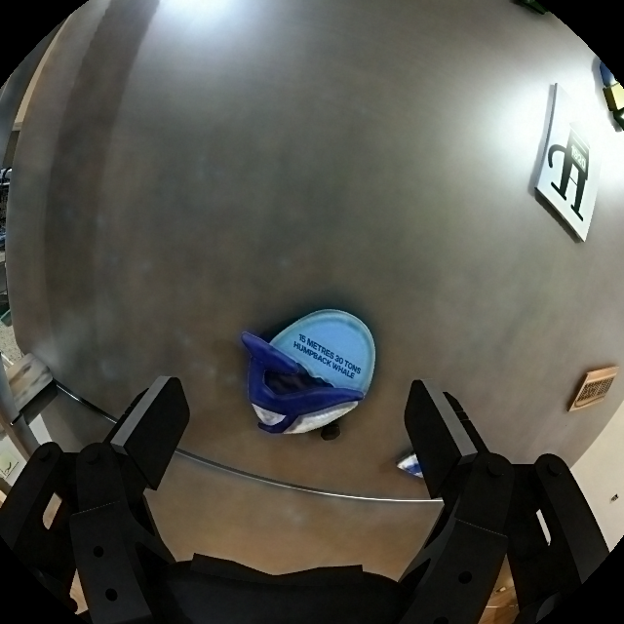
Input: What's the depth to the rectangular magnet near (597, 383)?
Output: about 135 mm
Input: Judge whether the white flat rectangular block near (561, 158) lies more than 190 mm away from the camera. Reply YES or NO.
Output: NO
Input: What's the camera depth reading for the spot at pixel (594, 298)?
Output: about 110 mm
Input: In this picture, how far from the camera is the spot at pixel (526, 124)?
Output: about 77 mm
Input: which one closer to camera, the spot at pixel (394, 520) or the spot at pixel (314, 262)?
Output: the spot at pixel (314, 262)
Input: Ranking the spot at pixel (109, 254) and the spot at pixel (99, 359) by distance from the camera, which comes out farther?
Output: the spot at pixel (99, 359)
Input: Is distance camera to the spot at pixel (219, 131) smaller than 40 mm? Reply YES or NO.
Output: NO
